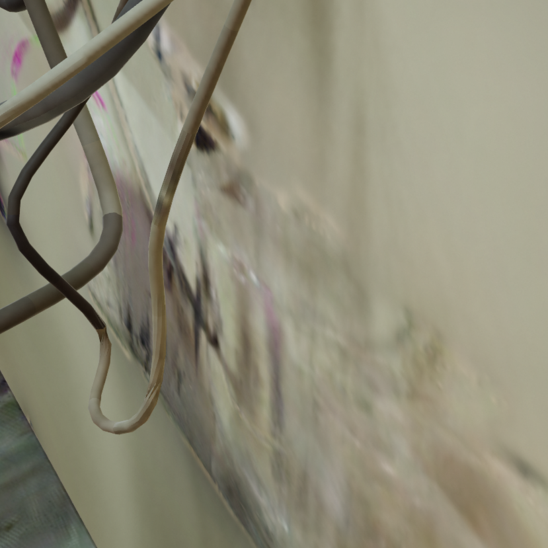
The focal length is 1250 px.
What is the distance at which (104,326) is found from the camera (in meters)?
0.603

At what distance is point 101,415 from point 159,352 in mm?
86

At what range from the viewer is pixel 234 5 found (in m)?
0.422

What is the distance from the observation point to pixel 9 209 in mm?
540

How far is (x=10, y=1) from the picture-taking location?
721mm

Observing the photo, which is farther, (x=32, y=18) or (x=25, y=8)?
(x=25, y=8)

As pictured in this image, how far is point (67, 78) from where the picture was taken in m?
0.402

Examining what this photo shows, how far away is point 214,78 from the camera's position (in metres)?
0.437

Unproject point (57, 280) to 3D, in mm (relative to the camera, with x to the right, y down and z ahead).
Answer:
(-98, 3, 569)

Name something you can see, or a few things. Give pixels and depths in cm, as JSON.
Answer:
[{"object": "thin cable", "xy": [153, 391], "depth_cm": 52.0}]

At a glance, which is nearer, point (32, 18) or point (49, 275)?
point (49, 275)

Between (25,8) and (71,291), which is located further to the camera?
(25,8)

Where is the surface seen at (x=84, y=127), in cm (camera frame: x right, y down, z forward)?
(-10.2, -7.9, 67.6)

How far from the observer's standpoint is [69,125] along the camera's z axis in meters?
0.550

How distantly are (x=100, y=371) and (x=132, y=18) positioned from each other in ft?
0.820

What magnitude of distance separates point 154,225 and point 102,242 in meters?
0.194

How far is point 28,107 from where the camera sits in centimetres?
40.4
